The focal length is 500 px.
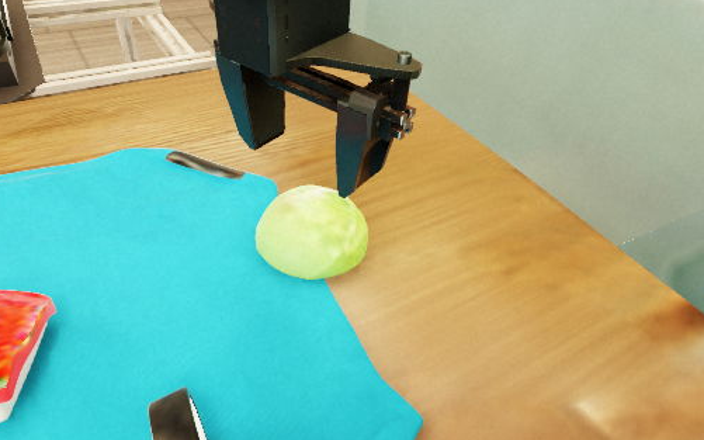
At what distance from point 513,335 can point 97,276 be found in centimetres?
21.2

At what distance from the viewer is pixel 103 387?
0.682 feet

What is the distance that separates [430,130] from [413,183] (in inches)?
2.91

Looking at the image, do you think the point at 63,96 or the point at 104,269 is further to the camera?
the point at 63,96

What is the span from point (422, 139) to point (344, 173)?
0.178 meters

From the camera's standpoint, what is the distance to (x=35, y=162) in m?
0.325

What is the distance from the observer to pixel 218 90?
1.356 feet

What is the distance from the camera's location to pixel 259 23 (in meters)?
0.167

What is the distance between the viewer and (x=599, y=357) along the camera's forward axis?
23.9 cm

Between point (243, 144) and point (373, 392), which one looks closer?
point (373, 392)

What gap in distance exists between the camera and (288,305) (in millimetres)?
248

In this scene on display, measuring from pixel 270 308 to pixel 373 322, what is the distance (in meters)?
0.051

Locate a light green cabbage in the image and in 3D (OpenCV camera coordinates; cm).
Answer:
(301,238), at (-2.6, 0.9, 25.5)

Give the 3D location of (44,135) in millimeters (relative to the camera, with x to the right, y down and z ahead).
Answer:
(-209, -57, 348)

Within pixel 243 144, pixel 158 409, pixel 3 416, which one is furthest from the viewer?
pixel 243 144

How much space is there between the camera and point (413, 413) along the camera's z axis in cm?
20.6

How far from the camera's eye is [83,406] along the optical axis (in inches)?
7.93

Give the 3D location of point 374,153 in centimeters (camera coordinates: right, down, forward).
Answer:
(1.1, -3.0, 23.0)
